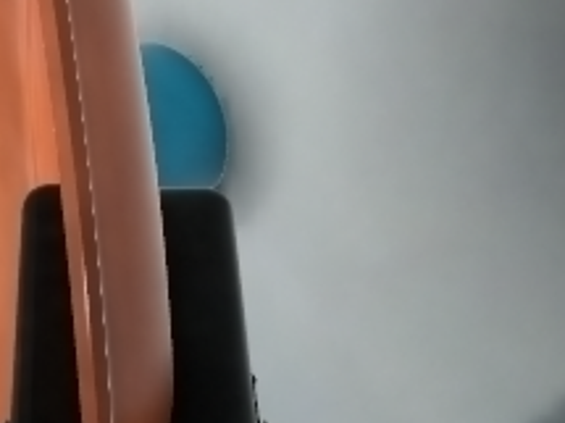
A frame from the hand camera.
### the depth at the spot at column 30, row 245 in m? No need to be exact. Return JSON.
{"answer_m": 0.14}

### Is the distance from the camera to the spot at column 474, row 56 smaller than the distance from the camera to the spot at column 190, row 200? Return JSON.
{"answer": false}

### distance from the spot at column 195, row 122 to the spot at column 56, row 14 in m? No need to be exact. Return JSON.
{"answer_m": 0.21}

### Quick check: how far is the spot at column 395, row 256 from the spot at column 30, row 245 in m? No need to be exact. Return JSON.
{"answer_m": 0.18}

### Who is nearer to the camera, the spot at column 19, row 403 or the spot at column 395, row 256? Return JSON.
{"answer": "spot at column 19, row 403"}

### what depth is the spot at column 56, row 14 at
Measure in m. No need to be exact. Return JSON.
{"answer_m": 0.11}

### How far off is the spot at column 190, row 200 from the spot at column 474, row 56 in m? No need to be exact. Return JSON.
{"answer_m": 0.16}

